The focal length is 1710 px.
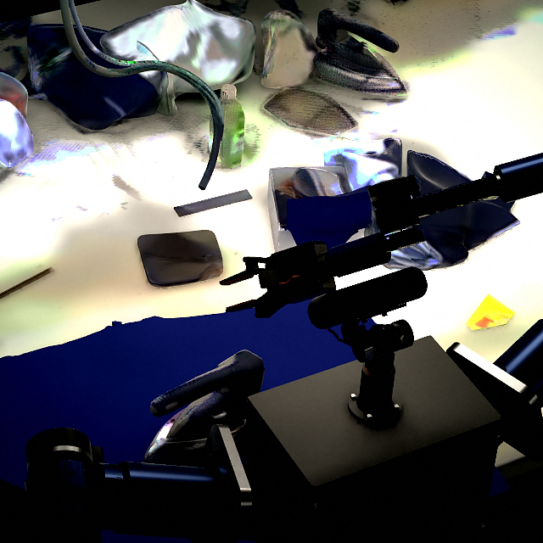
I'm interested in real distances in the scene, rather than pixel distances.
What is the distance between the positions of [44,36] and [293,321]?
0.99m

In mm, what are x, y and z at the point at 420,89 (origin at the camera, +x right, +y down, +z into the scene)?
(321, -392, 3682)

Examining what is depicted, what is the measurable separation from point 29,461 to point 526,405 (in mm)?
679

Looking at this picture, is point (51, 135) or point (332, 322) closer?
point (332, 322)

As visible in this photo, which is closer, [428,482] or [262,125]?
[428,482]

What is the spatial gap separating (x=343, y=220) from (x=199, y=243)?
284 millimetres

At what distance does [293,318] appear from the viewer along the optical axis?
3.07m

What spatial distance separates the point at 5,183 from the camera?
335.8 cm

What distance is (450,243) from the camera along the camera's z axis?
3.21m

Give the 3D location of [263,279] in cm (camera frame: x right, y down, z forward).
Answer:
(-1.3, 1.3, 266.5)

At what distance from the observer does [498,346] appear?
3061 millimetres

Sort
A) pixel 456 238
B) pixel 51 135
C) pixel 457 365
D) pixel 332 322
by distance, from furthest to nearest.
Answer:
pixel 51 135
pixel 456 238
pixel 457 365
pixel 332 322

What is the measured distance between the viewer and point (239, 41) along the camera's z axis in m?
3.59

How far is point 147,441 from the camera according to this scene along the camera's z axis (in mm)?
2835

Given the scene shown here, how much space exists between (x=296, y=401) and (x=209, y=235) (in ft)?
3.37

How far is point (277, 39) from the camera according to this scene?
367.6cm

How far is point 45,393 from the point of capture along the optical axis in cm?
288.9
